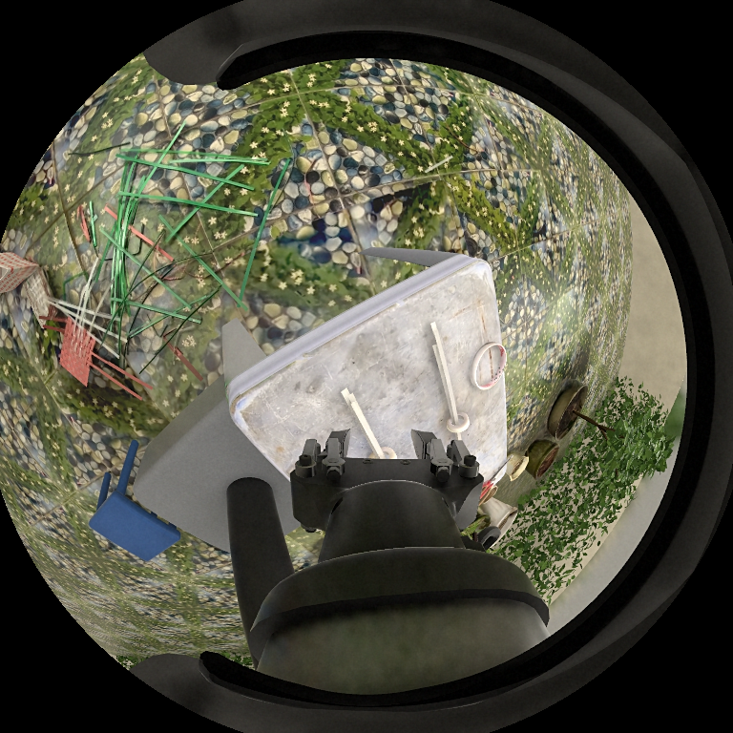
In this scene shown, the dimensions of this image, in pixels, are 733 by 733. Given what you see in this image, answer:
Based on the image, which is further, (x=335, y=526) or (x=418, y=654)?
(x=335, y=526)

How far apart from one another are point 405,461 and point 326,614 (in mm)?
110

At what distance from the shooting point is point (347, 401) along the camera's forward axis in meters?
0.329

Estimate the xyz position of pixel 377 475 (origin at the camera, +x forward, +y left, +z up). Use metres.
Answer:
(0.118, -0.005, -0.051)

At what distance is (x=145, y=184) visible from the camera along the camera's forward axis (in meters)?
0.425

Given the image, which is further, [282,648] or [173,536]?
[173,536]

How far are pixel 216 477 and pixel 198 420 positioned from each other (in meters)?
0.162

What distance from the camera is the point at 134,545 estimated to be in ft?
1.589

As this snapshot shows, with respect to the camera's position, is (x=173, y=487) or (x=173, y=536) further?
(x=173, y=536)

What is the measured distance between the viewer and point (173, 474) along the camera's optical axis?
0.495m

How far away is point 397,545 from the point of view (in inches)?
2.07

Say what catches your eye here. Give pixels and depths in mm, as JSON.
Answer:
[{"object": "green strip", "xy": [241, 211], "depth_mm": 585}]

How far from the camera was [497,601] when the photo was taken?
2.8 centimetres

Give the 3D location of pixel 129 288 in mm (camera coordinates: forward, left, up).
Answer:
(514, 664, 218)

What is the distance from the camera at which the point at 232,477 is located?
22.39 inches

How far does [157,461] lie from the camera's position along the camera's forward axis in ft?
1.571

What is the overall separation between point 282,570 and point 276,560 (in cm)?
2.3

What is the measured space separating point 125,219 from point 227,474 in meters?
0.755
